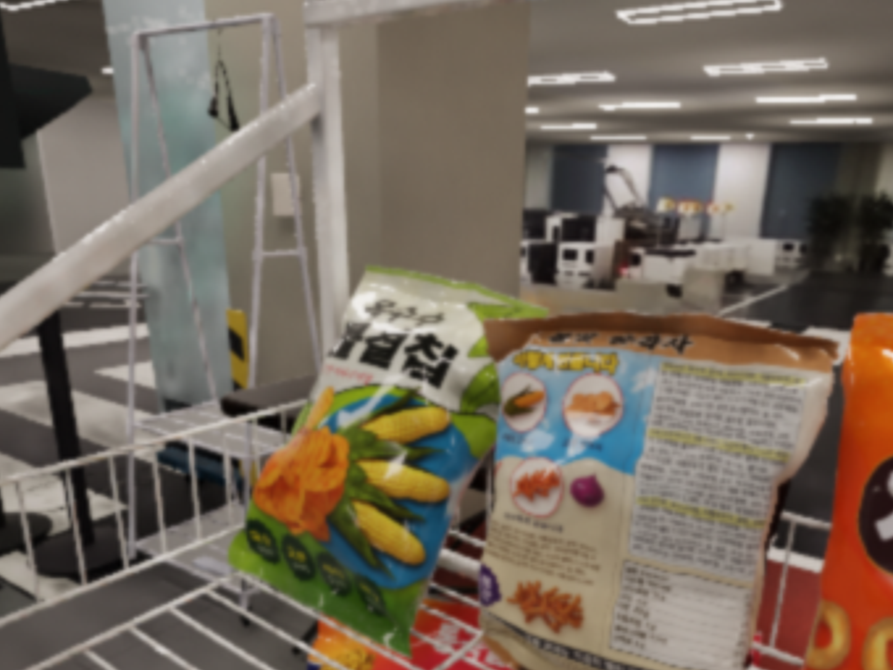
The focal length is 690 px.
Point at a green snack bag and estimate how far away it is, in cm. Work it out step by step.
Location: (379, 382)
Edges: (318, 609), (447, 279)
Apparent size = √((447 − 318)² + (609 − 279)²) = 354 px
Physical size ≈ 21.9 cm
Distance from the camera = focal length × physical size / apparent size = 690 × 21.9 / 354 = 42.7 cm
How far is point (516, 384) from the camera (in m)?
0.349
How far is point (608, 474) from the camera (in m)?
0.310
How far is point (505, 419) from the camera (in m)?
0.356
